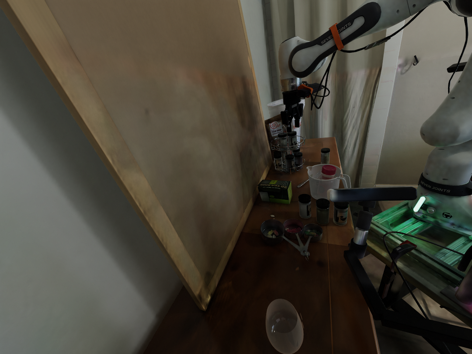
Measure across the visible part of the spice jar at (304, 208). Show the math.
Actual span ≈ 9.8 cm
Endpoints: (304, 193), (304, 218)
Span in the image = 218 - 193 = 25 px
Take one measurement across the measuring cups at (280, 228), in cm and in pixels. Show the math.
Actual span ≈ 16.6 cm
Endpoints: (264, 221), (309, 241)
Span in the image = sqrt((309 - 264)^2 + (241 - 221)^2) = 49 px
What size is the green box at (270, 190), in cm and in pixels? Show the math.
Actual span ≈ 15.0 cm
Endpoints: (258, 190), (291, 192)
Span in the image = sqrt((291 - 258)^2 + (192 - 190)^2) = 33 px
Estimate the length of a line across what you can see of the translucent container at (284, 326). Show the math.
Actual span ≈ 8.0 cm
Endpoints: (265, 326), (303, 326)
Span in the image = 303 - 265 = 38 px
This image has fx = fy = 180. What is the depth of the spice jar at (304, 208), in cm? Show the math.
Depth = focal length * actual span / span in the image = 180 * 9.8 / 25 = 70.6 cm
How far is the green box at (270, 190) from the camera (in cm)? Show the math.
Depth = focal length * actual span / span in the image = 180 * 15.0 / 33 = 81.8 cm
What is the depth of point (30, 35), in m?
0.223
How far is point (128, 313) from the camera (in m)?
0.450
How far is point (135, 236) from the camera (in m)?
0.467
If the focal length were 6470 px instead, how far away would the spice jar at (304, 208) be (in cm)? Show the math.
Depth = focal length * actual span / span in the image = 6470 * 9.8 / 25 = 2536.2 cm
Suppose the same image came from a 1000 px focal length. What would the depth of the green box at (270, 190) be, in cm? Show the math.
Depth = focal length * actual span / span in the image = 1000 * 15.0 / 33 = 454.5 cm
